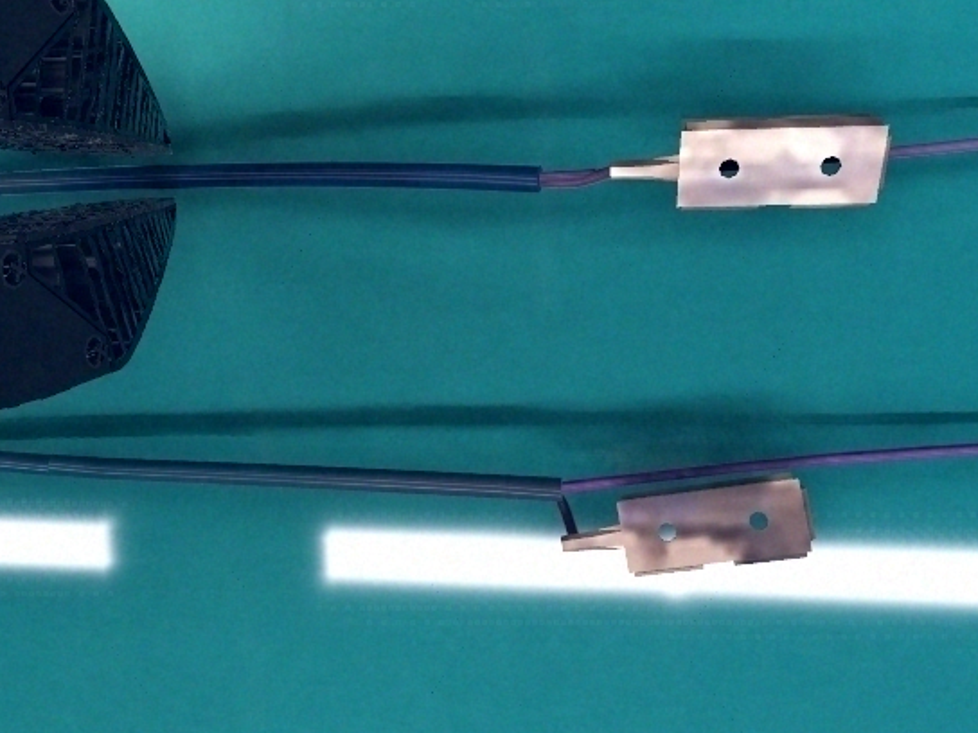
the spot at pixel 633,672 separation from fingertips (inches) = 6.4
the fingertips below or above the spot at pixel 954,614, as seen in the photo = above
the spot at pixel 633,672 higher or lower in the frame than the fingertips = lower
